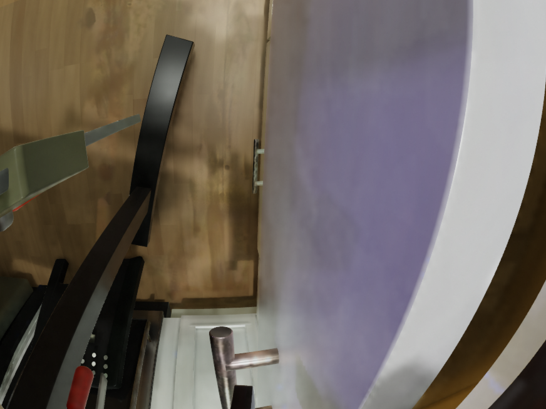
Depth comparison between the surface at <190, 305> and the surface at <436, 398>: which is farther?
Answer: the surface at <190, 305>
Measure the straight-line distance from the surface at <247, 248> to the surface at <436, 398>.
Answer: 81.6 cm
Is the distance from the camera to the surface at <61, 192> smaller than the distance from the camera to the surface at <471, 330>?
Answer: nope
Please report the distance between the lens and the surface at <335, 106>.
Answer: 6.6 cm
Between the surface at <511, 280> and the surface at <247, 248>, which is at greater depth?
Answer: the surface at <247, 248>
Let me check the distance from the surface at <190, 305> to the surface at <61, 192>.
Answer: 68.3 cm
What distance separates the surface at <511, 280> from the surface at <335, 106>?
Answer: 34.5 cm
